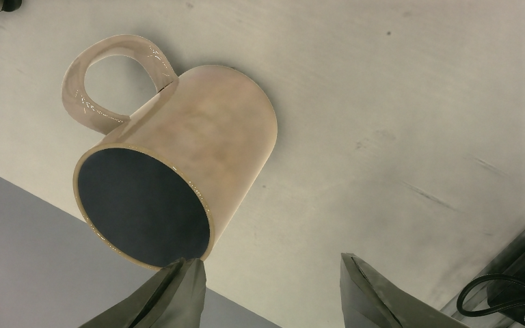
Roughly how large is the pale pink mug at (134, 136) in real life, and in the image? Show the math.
Actual span ≈ 11.4 cm
Edge pixels: (60, 91), (241, 201)
Apparent span = √((241 - 60)² + (201 - 91)²) = 212 px
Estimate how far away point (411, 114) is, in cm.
30.6
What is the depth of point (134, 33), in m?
0.342
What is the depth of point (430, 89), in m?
0.293
